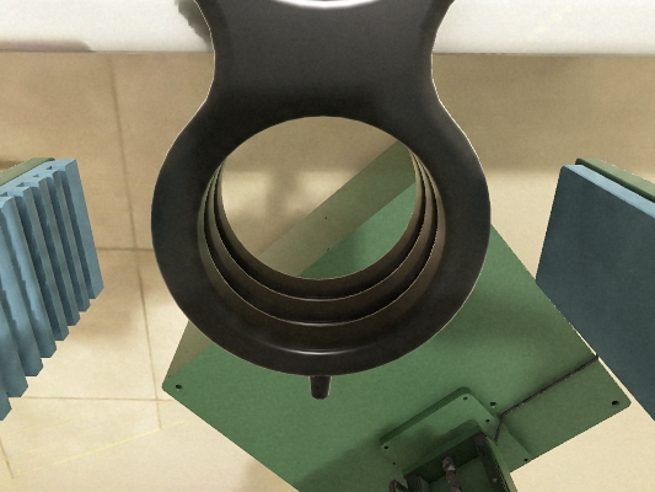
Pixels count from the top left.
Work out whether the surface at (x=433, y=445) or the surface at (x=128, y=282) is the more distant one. The surface at (x=128, y=282).
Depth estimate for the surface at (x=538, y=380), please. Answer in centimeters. It's about 71.1cm away.
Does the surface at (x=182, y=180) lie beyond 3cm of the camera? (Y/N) Y.
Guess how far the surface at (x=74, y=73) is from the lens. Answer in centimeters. About 74.0cm from the camera.
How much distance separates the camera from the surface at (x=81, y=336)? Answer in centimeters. Estimated at 95.2cm.
